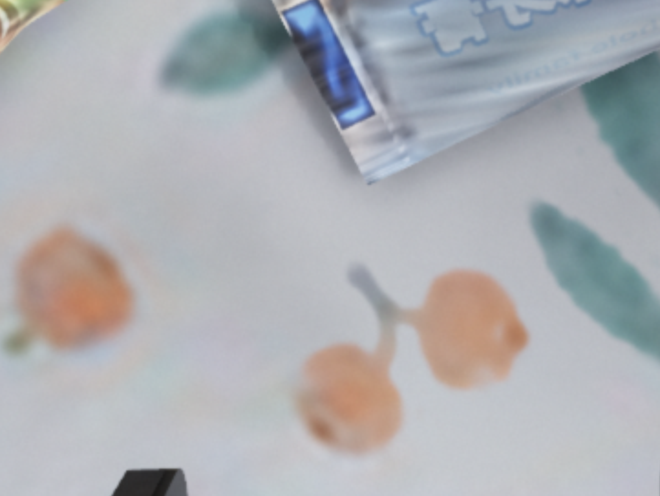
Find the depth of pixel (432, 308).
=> 0.245 meters
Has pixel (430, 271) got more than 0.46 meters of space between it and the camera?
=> nope
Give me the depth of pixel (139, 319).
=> 0.249 meters
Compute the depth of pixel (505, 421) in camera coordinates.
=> 0.249 meters
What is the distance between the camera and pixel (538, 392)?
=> 0.247 meters
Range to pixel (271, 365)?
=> 0.249 meters
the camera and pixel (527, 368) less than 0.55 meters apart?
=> yep
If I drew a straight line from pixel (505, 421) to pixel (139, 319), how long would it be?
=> 0.081 meters
